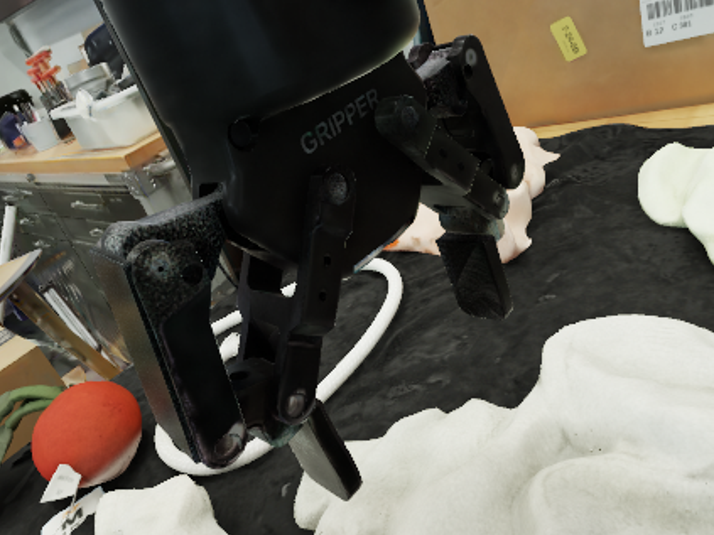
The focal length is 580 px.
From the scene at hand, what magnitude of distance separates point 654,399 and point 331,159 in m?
0.20

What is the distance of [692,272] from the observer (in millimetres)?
423

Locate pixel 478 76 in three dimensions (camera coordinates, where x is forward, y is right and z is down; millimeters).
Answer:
(194, 41, -65)

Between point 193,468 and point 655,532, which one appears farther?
point 193,468

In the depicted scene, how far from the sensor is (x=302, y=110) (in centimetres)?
14.6

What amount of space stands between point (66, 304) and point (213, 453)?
1755 millimetres

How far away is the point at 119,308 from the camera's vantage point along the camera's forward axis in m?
0.14

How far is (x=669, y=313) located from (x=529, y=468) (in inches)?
7.41

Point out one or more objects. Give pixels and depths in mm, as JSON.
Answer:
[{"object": "white tub", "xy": [120, 107], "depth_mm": 1141}, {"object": "red plush toy", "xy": [91, 441], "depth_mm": 407}]

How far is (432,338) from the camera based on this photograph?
45.8cm

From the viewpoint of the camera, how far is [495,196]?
0.20 m

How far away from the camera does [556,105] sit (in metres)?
0.74

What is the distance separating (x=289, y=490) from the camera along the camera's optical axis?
1.226ft

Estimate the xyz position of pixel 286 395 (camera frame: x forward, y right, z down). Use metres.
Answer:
(0.150, -0.018, 0.033)

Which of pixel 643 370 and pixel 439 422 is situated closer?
pixel 643 370

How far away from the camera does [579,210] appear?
0.55 metres

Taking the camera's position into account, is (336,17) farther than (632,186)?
No

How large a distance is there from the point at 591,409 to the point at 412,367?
17.0cm
